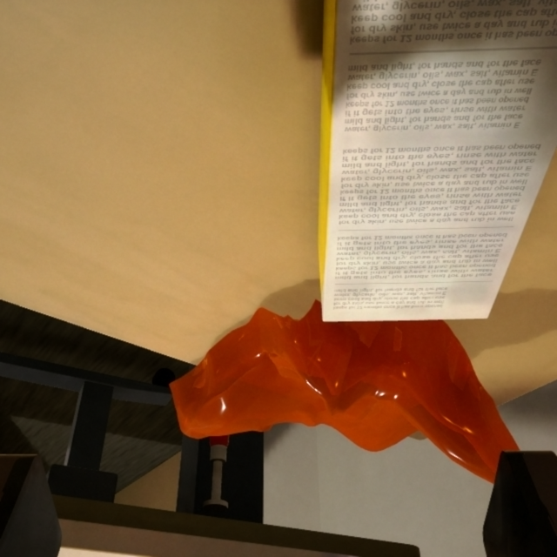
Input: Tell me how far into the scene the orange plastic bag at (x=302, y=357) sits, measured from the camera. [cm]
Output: 21.9
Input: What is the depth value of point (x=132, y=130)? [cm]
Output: 17.5
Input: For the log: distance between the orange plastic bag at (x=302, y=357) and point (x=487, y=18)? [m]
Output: 0.133
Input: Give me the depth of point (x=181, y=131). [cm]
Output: 17.5
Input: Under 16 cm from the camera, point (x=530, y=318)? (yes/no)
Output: no
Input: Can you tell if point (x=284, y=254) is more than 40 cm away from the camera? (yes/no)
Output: no
